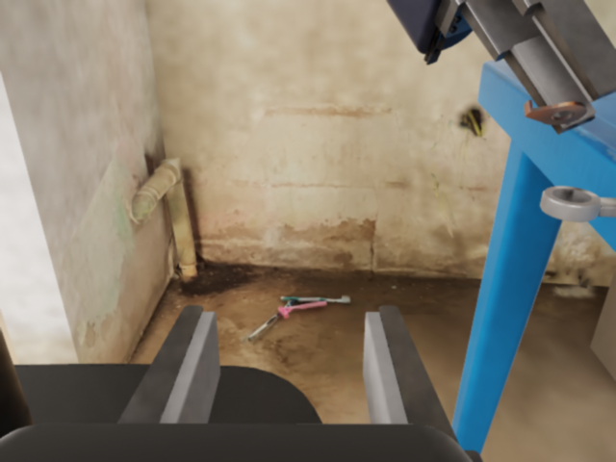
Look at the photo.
Q1. Which has the larger distance to the camera, the silver wrench near <582, 204> or the surface at <472, 366>?
A1. the surface at <472, 366>

Q2. how far away is the surface at <565, 211> from the camera in this shot
A2. ~209 mm

Q3. Depth to the surface at <386, 327>, please.
A3. ~107 mm

Q4. Range to the surface at <534, 227>?
A4. ~592 mm

Q5. what's the real distance the silver wrench near <582, 204> to the surface at <472, 366>
A5. ~567 mm

Q6. How far away from the viewer does the surface at <538, 77> sit?
A6. ~243 mm

Q7. What's the depth to the surface at <602, 214>?
A7. ~213 mm

